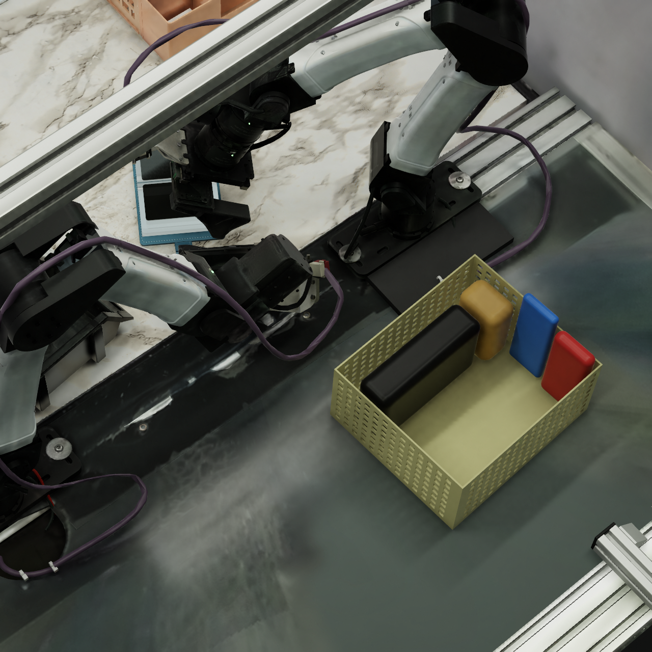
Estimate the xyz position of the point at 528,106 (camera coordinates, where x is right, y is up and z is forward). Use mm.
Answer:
(265, 286, 2340)

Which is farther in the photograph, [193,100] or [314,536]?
[314,536]

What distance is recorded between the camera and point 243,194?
7.382 ft

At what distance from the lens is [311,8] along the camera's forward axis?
1.119m

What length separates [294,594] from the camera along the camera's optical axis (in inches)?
77.92

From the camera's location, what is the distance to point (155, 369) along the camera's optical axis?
2.116m

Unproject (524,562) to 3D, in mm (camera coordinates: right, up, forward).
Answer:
(222, -265, 2010)

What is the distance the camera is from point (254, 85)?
1.963m

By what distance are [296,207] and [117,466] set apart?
0.416m

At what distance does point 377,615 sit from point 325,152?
62.9cm

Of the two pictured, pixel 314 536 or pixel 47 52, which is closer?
pixel 314 536

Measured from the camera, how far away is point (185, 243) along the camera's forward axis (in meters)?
2.205

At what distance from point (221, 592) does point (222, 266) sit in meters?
0.360

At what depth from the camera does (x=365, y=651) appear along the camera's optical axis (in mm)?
1949

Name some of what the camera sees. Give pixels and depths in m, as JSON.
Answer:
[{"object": "blue block", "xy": [531, 334], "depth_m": 2.068}, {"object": "black block", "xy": [410, 372], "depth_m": 2.012}]

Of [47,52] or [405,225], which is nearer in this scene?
[405,225]

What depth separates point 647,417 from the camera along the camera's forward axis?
2.110 metres

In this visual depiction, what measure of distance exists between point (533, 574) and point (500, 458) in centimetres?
14.2
